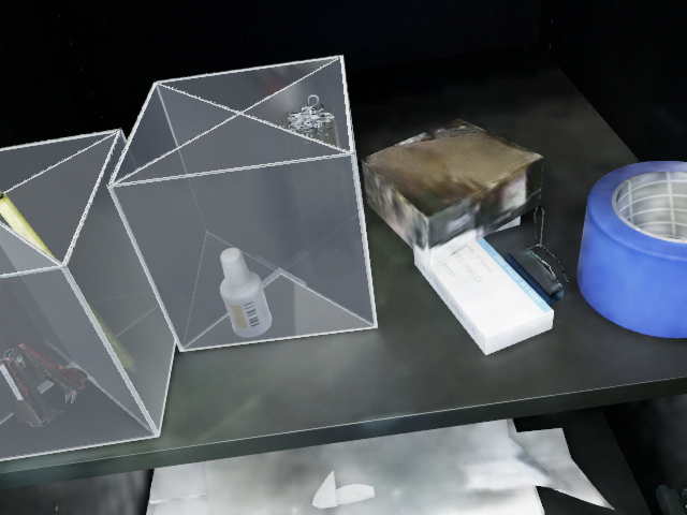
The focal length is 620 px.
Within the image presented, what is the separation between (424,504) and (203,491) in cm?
24.7

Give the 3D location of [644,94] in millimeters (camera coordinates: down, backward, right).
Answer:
(-147, -557, 272)

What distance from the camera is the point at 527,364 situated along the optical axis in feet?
1.370

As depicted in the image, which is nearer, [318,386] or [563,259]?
[318,386]

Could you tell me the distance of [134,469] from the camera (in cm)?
41.4

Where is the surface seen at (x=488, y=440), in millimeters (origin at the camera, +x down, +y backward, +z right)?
(217, -734, 173)

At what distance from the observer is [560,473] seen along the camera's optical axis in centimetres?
72.2

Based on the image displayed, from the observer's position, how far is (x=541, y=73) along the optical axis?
74.7 centimetres

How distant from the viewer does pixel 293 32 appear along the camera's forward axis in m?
0.789

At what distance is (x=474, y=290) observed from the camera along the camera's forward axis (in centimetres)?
45.2

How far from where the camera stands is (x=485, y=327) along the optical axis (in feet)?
1.387

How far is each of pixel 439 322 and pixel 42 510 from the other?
37.8cm

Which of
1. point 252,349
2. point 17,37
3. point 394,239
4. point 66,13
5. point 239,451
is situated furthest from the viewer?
point 66,13

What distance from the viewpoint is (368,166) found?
513mm

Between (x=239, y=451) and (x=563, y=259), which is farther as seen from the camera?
(x=563, y=259)

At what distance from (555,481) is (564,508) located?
0.032 metres

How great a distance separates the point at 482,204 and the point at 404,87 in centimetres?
34.1

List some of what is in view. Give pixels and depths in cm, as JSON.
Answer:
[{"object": "clear plastic box", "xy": [295, 258], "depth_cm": 41.4}, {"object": "binder clip", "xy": [553, 290], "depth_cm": 45.1}, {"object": "cardboard box", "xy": [447, 201], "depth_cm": 45.9}]
